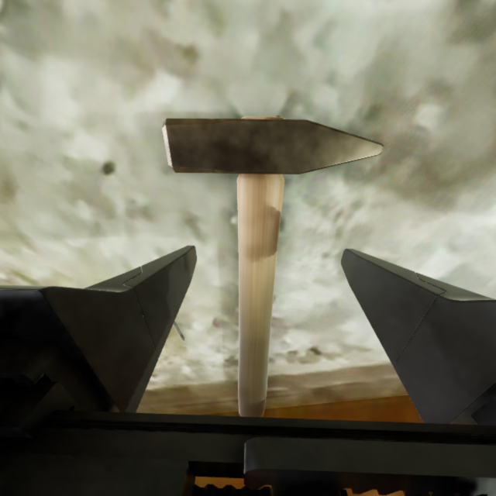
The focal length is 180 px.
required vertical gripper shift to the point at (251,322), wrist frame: Down: 67 mm.
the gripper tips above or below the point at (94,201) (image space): Below.
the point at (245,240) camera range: 116 mm.
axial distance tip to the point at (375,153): 7 mm.
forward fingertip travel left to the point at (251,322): 7 mm.
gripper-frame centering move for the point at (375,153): Right: 50 mm / up: 54 mm.
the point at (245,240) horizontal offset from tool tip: Left: 14 mm.
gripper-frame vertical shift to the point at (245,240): Up: 5 mm.
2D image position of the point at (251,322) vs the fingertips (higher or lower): Lower.
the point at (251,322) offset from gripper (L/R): Left: 10 mm.
